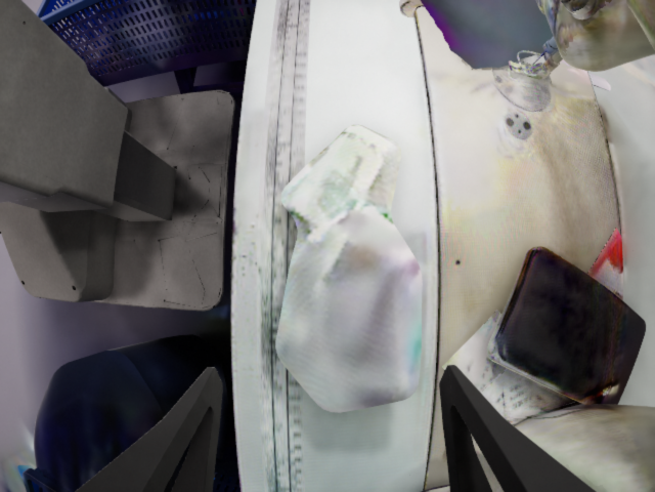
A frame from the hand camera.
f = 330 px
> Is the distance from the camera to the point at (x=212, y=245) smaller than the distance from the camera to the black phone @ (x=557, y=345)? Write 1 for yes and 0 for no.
0
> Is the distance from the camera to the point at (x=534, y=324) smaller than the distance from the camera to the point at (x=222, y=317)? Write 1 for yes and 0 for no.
1
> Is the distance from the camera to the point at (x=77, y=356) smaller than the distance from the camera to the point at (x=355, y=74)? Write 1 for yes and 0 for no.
0
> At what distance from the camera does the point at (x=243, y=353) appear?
186 mm
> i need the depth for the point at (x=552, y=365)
175 mm
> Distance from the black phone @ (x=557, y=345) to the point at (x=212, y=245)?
614 mm
